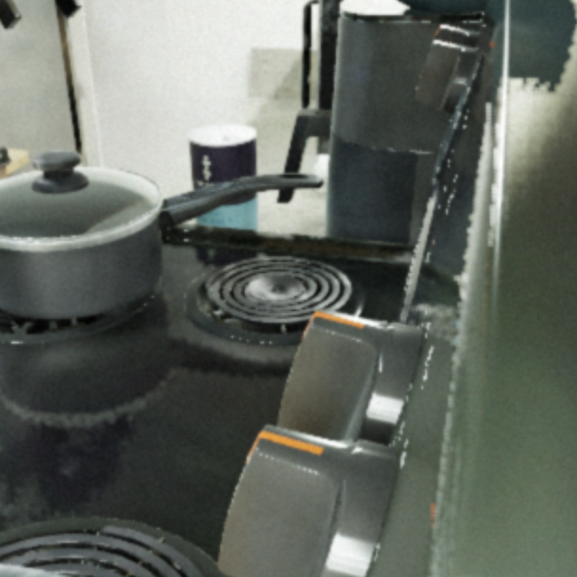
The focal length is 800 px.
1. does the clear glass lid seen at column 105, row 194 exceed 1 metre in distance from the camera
Nope
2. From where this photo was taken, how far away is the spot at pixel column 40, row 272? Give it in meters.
0.709 metres
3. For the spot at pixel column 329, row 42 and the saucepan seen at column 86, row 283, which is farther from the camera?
The spot at pixel column 329, row 42
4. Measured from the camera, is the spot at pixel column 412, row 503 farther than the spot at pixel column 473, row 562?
Yep
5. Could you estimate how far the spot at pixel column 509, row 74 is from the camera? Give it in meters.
0.384 metres
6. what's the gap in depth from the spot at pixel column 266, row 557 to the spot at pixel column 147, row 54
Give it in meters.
1.573 metres
